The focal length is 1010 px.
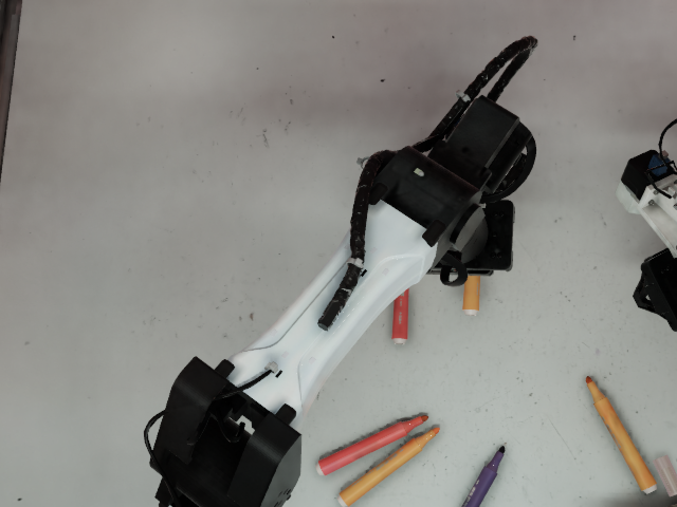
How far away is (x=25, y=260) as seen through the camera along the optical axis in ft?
3.68

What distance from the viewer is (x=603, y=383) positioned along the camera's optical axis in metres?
1.00

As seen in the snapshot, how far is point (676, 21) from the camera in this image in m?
1.08

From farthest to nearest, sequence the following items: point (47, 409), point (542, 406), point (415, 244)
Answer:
point (47, 409) > point (542, 406) > point (415, 244)

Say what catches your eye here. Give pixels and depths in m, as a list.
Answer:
- orange pen (467, 307): 0.992 m
- pinkish-red pen (387, 433): 1.005 m
- purple pen (474, 494): 0.980 m

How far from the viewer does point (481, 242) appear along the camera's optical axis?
2.937 ft

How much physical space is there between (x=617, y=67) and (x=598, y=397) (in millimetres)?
354

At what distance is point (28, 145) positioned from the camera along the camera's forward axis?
1154 millimetres

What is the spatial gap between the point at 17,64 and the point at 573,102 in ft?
2.09

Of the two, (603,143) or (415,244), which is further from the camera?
(603,143)

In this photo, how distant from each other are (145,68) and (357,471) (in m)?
0.51

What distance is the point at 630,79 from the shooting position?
107.0 cm

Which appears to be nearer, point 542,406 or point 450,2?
point 542,406

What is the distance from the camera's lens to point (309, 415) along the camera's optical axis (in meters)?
1.04

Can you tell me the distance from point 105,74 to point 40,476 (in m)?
0.46

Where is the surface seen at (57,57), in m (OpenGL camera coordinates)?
(-0.327, 0.228, -1.174)

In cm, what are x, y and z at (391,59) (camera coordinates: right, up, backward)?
(5.9, 21.4, -111.4)

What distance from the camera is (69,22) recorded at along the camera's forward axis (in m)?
1.18
